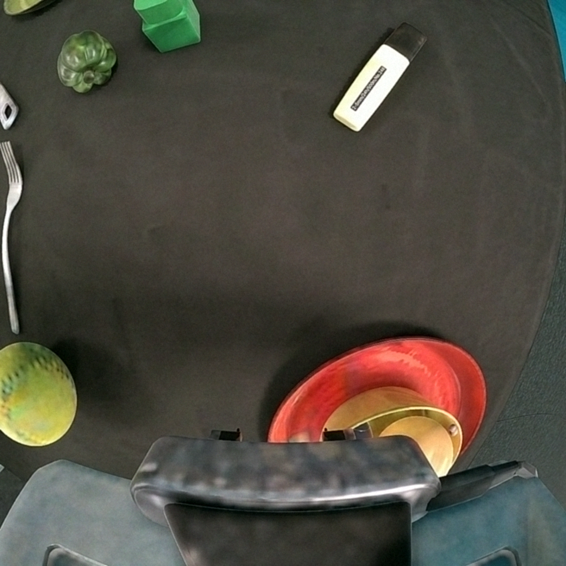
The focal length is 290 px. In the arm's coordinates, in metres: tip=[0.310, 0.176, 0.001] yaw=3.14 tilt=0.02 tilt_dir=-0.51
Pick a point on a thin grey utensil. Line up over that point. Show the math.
Thin grey utensil: pixel (12, 169)
Going straight down, the gripper lands at: (284, 363)
Error right in the image ≈ -0.248 m
Error up in the image ≈ 0.170 m
Image right, in the arm's axes = (cos(yaw), sin(yaw)) = (cos(3.14), sin(3.14)) = (-1.000, 0.002)
Image up, in the arm's axes = (-sin(yaw), cos(yaw)) = (-0.002, -1.000)
Move = error right * image right + error up * image up = -0.248 * (-1.000, 0.002) + 0.170 * (-0.002, -1.000) = (0.248, -0.170) m
New position = tip + move = (0.310, 0.176) + (0.248, -0.170) = (0.558, 0.006) m
Distance to move = sqrt(0.248^2 + (-0.170)^2) = 0.301 m
Lined up before moving (within 0.02 m)? 0.301 >= 0.02, so no
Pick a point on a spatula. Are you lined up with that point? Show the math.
Spatula: pixel (14, 110)
Going straight down, the gripper lands at: (284, 363)
Error right in the image ≈ -0.252 m
Error up in the image ≈ 0.231 m
Image right, in the arm's axes = (cos(yaw), sin(yaw)) = (cos(3.14), sin(3.14)) = (-1.000, 0.002)
Image up, in the arm's axes = (-sin(yaw), cos(yaw)) = (-0.002, -1.000)
Move = error right * image right + error up * image up = -0.252 * (-1.000, 0.002) + 0.231 * (-0.002, -1.000) = (0.252, -0.232) m
New position = tip + move = (0.310, 0.176) + (0.252, -0.232) = (0.562, -0.056) m
Distance to move = sqrt(0.252^2 + (-0.232)^2) = 0.343 m
Lined up (within 0.02 m)? 0.343 >= 0.02, so no
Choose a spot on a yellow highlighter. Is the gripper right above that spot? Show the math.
Yellow highlighter: pixel (362, 101)
Going straight down, the gripper lands at: (284, 363)
Error right in the image ≈ 0.051 m
Error up in the image ≈ 0.183 m
Image right, in the arm's axes = (cos(yaw), sin(yaw)) = (cos(3.14), sin(3.14)) = (-1.000, 0.002)
Image up, in the arm's axes = (-sin(yaw), cos(yaw)) = (-0.002, -1.000)
Move = error right * image right + error up * image up = 0.051 * (-1.000, 0.002) + 0.183 * (-0.002, -1.000) = (-0.051, -0.183) m
New position = tip + move = (0.310, 0.176) + (-0.051, -0.183) = (0.259, -0.007) m
Distance to move = sqrt((-0.051)^2 + (-0.183)^2) = 0.190 m
Lined up (within 0.02 m)? 0.190 >= 0.02, so no
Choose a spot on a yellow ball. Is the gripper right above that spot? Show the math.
Yellow ball: pixel (50, 406)
Going straight down, the gripper lands at: (284, 363)
Error right in the image ≈ -0.180 m
Error up in the image ≈ -0.022 m
Image right, in the arm's axes = (cos(yaw), sin(yaw)) = (cos(3.14), sin(3.14)) = (-1.000, 0.002)
Image up, in the arm's axes = (-sin(yaw), cos(yaw)) = (-0.002, -1.000)
Move = error right * image right + error up * image up = -0.180 * (-1.000, 0.002) + (-0.022) * (-0.002, -1.000) = (0.180, 0.022) m
New position = tip + move = (0.310, 0.176) + (0.180, 0.022) = (0.490, 0.198) m
Distance to move = sqrt(0.180^2 + 0.022^2) = 0.181 m
Lined up (within 0.02 m)? 0.181 >= 0.02, so no
